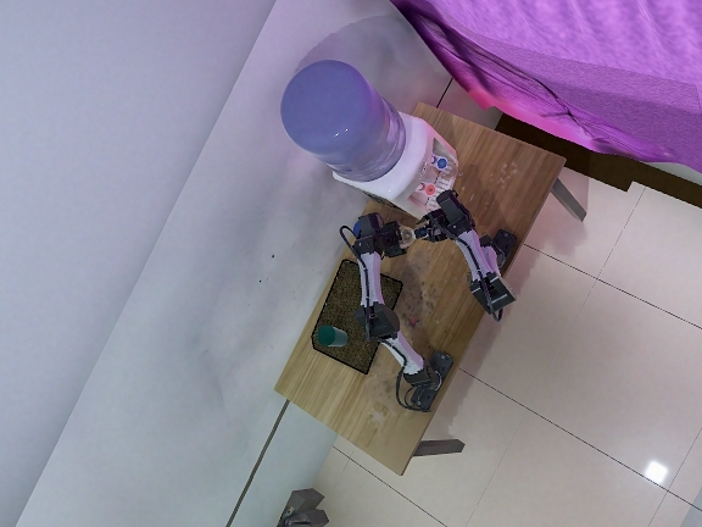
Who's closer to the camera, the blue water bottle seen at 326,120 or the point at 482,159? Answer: The closer one is the blue water bottle seen at 326,120.
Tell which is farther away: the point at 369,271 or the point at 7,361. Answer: The point at 369,271 is the farther one.
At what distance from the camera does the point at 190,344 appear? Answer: Depth: 2.48 m.
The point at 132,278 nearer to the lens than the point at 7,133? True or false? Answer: False
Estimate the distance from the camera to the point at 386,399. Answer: About 2.75 m from the camera.
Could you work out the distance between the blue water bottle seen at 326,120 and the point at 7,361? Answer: roughly 1.01 m
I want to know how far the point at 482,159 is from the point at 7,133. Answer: Around 1.59 m, point to point.
